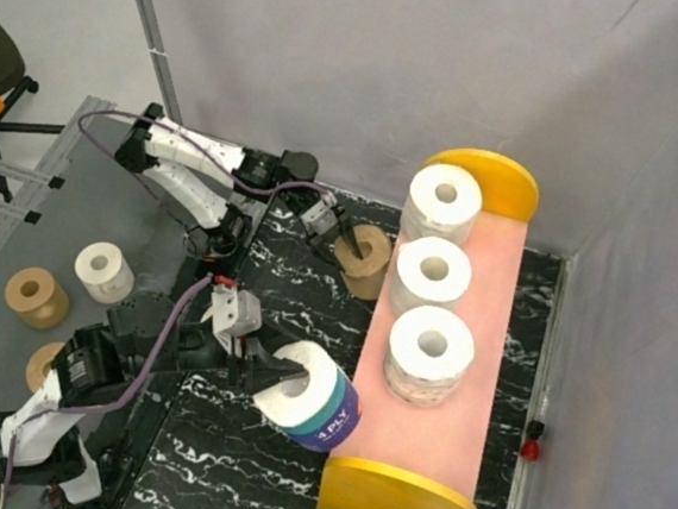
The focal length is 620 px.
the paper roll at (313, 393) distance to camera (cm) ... 75.4
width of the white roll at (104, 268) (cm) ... 10.2
